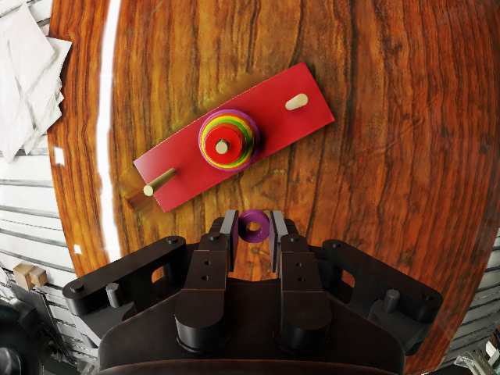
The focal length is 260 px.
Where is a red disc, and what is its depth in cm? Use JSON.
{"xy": [234, 141], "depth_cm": 16.8}
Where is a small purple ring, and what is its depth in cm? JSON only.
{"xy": [249, 217], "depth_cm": 15.2}
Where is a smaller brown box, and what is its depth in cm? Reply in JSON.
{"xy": [35, 273], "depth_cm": 26.6}
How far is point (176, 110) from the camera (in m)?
0.224
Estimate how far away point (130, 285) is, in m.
0.082
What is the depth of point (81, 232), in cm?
26.0
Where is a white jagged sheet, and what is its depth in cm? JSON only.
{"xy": [55, 111], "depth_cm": 21.6}
